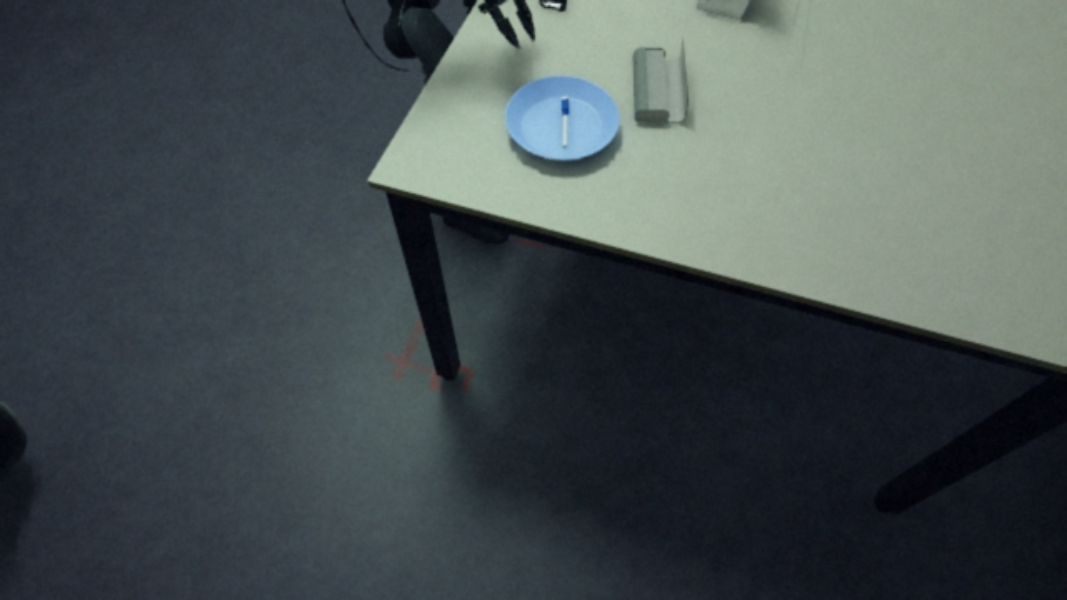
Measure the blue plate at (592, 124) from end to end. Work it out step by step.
Physical span ≈ 18.7 cm
Edge pixels: (505, 117), (619, 117)
Span in pixels = 619 - 505 = 114 px
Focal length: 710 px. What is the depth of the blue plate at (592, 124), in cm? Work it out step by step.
Distance from the camera = focal length * physical span / span in pixels = 710 * 18.7 / 114 = 116.5 cm
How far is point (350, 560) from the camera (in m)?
1.574
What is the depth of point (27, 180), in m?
2.121
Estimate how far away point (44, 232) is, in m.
2.025
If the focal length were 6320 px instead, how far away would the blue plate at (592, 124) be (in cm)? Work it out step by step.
Distance from the camera = focal length * physical span / span in pixels = 6320 * 18.7 / 114 = 1036.7 cm
